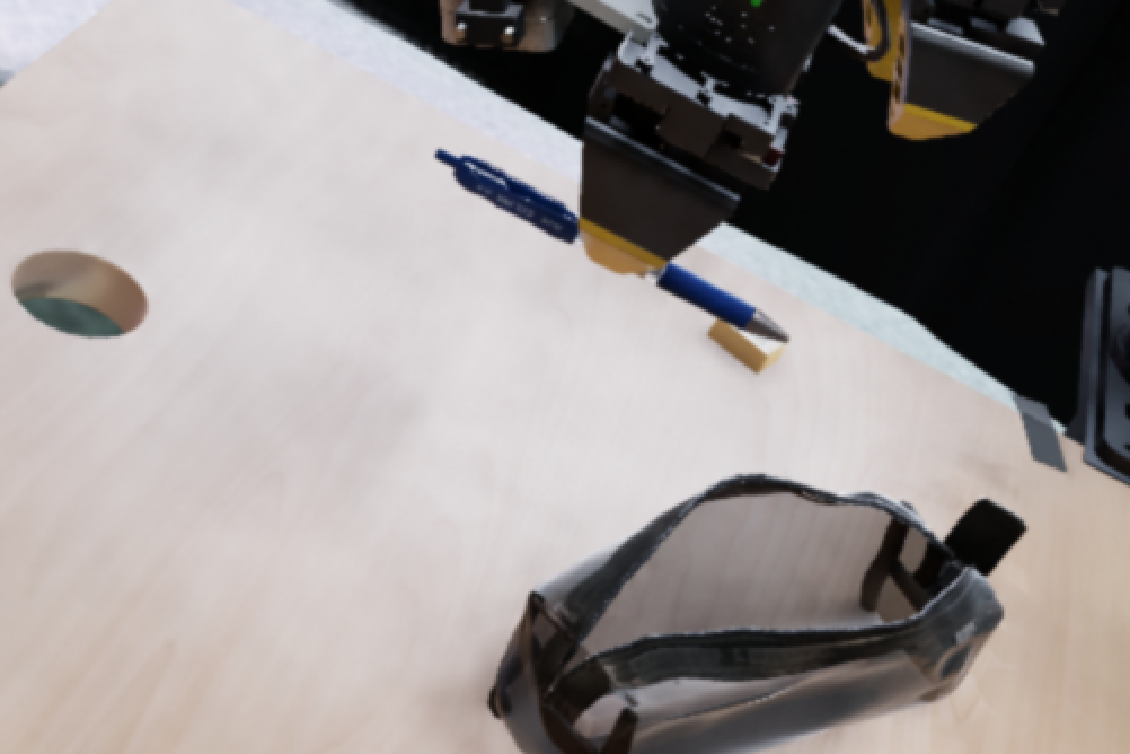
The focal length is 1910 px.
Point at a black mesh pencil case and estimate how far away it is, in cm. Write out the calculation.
Pixel: (659, 655)
Endpoints: (717, 482), (795, 742)
Apparent size = sqrt((795 - 717)^2 + (742 - 482)^2) = 271 px
True size ≈ 9.9 cm
Distance from the camera = focal length * true size / apparent size = 1910 * 9.9 / 271 = 69.8 cm
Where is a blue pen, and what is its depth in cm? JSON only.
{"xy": [531, 202], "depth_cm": 71.1}
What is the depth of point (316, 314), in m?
0.792
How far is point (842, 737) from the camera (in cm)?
74.7
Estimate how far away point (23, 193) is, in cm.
76.5
